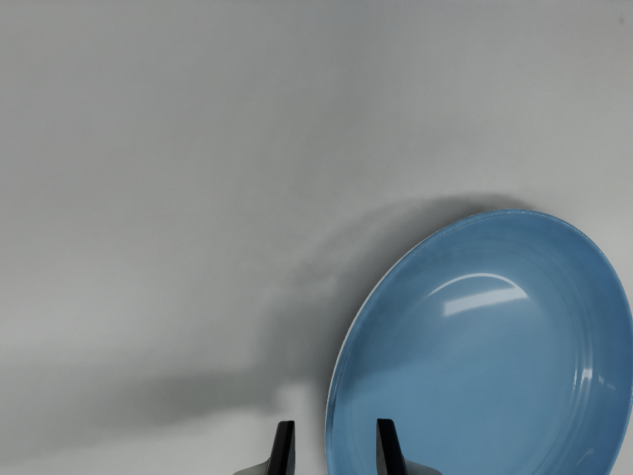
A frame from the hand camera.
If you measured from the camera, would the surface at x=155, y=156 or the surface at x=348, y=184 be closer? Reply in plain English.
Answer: The surface at x=155, y=156 is the nearer one.
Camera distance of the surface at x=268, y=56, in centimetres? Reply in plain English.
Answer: The depth is 19.0 cm.
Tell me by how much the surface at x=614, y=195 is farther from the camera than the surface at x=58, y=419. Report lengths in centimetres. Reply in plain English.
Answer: Looks like 9.7 cm.
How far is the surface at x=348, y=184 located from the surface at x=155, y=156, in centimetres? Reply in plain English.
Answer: Around 8.7 cm.
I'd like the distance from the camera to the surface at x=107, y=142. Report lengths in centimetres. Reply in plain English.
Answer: Looks like 17.2 cm.
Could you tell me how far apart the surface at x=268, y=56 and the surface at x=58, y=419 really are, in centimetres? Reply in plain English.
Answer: Roughly 17.4 cm.
